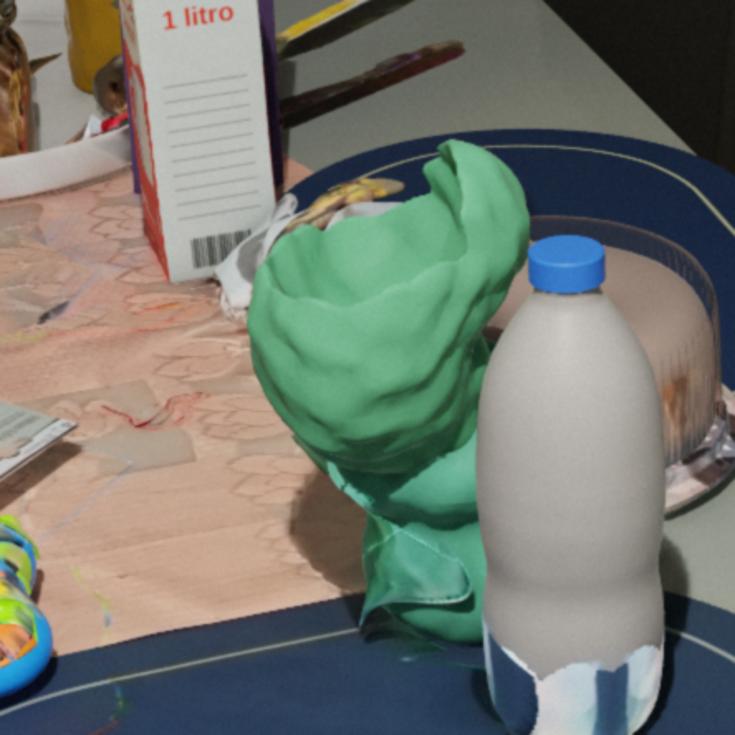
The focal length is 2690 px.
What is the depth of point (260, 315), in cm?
108.6
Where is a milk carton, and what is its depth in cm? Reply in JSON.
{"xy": [220, 189], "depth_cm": 154.4}
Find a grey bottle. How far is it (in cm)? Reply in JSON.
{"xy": [543, 399], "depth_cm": 103.5}
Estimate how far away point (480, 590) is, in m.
1.161
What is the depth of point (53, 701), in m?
1.161
